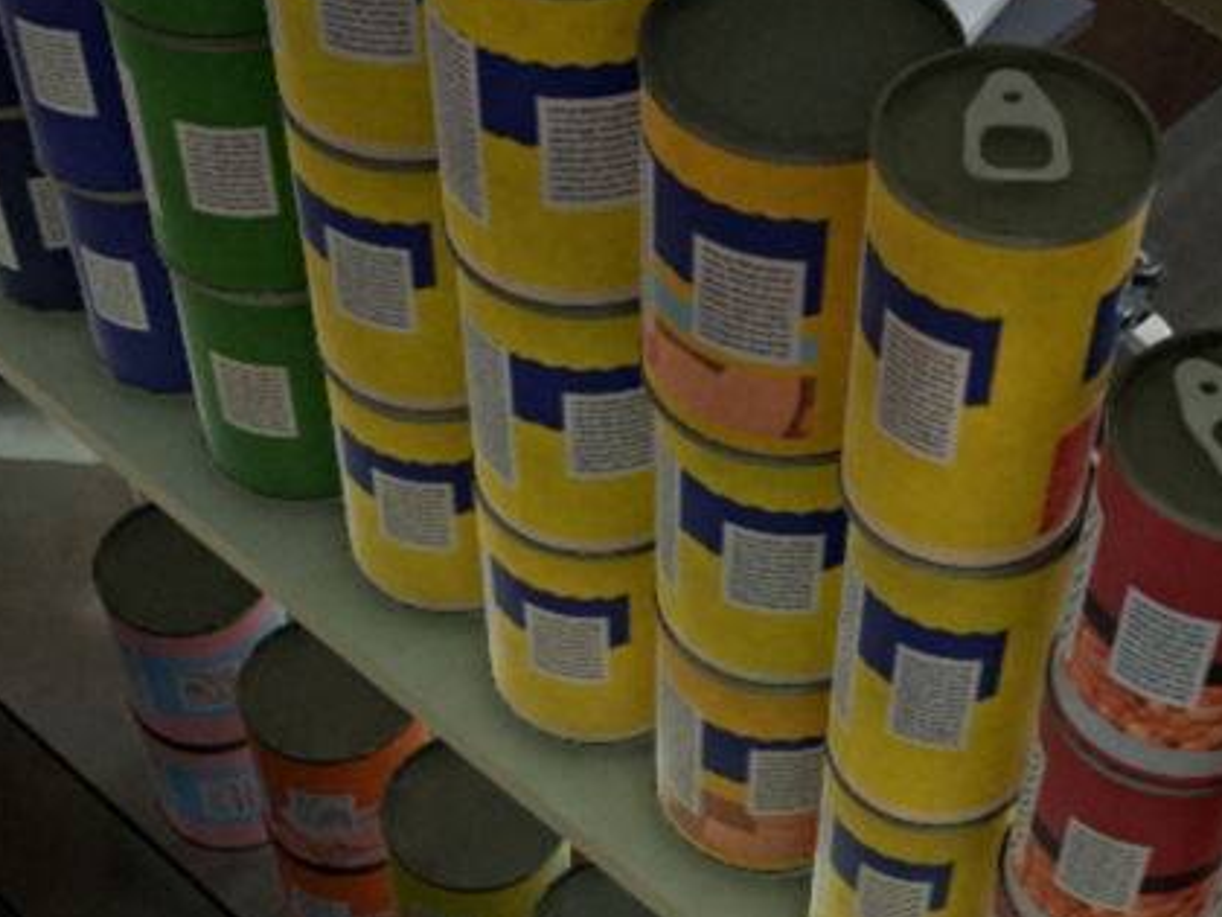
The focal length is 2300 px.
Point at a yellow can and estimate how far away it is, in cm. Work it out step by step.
Location: (1005, 330)
Edge pixels: (918, 570), (1038, 46)
Span in the image = sqrt((1038 - 918)^2 + (570 - 46)^2) = 538 px
True span: about 10.5 cm
Depth = focal length * true span / span in the image = 2300 * 10.5 / 538 = 44.9 cm
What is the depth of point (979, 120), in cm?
41.9
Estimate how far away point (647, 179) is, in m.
0.472
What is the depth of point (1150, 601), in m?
0.436
